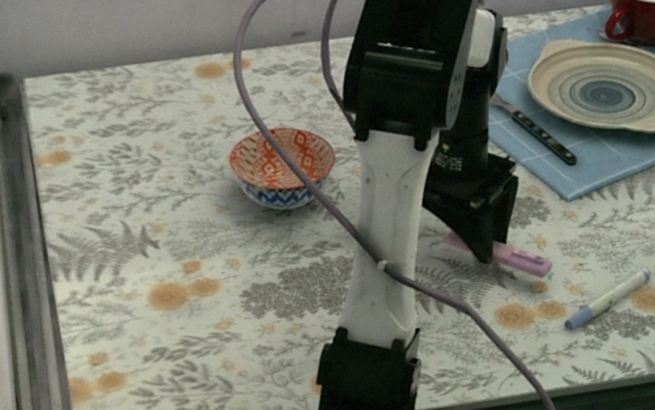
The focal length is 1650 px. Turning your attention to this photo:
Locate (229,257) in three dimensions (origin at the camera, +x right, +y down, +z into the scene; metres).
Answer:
(-0.107, 0.058, 1.804)

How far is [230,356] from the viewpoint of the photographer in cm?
167.4

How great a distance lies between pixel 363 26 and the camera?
1397 mm

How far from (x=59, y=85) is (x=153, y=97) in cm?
12.7

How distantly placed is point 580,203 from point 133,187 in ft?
1.680

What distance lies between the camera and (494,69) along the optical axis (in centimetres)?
162.8

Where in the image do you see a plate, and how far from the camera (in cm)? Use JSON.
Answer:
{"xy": [650, 93], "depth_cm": 203.8}

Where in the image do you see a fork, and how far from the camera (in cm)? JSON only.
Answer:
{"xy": [555, 146], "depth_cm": 194.9}

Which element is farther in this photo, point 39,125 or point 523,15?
point 523,15

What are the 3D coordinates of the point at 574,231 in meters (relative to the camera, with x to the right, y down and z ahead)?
(0.273, 0.029, 1.838)

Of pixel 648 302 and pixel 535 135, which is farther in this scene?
pixel 535 135

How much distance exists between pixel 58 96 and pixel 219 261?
40.0 centimetres

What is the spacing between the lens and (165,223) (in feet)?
6.084

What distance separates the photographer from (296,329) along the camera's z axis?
170.7 cm

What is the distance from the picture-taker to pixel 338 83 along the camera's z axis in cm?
208.6

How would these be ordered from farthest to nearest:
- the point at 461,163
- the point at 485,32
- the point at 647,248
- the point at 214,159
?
1. the point at 214,159
2. the point at 647,248
3. the point at 461,163
4. the point at 485,32

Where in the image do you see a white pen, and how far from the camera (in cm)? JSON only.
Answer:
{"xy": [639, 280], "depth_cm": 175.5}

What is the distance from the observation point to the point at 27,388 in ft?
5.575

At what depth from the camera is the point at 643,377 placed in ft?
5.420

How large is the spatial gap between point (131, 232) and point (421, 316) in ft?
1.146

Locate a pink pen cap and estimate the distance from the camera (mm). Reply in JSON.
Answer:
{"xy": [533, 268], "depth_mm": 1735}
